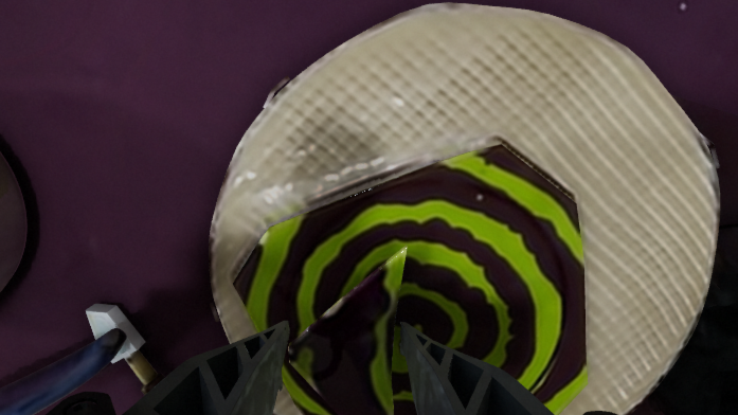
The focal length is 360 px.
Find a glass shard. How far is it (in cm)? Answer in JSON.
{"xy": [359, 365], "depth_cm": 11.9}
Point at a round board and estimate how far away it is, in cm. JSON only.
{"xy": [589, 125], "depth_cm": 13.2}
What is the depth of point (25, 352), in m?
0.157
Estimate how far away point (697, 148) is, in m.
0.134
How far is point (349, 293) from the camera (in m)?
0.116
